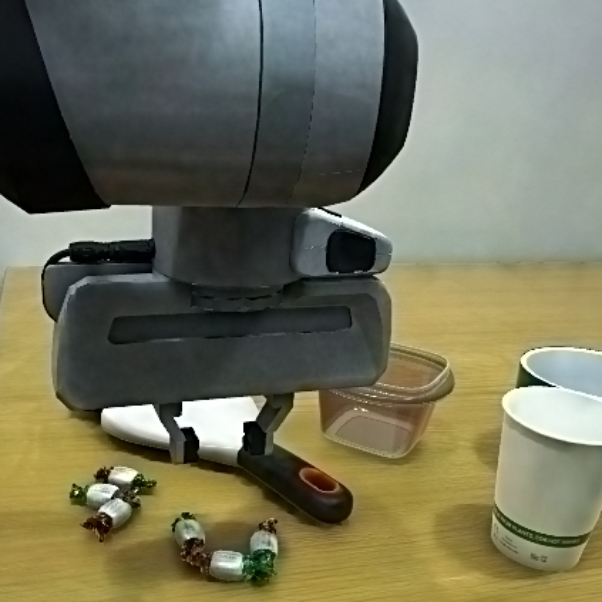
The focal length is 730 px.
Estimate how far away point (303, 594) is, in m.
0.48
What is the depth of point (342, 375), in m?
0.44
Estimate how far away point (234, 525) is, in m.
0.54
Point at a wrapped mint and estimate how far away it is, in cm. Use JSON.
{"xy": [239, 569], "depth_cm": 48.0}
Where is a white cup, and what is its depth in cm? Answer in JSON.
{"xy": [548, 486], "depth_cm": 48.2}
